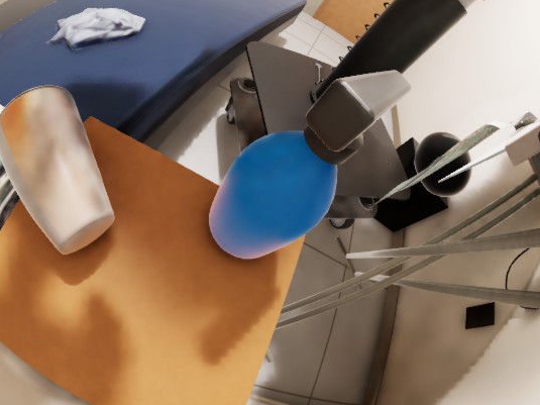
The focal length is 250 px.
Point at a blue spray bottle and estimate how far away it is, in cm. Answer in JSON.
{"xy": [275, 169], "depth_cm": 14.6}
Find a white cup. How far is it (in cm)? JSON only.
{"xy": [55, 142], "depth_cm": 13.9}
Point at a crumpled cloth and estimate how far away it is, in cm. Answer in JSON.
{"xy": [109, 22], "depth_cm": 43.6}
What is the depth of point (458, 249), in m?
0.32
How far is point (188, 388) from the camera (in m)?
0.19
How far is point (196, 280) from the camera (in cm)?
22.5
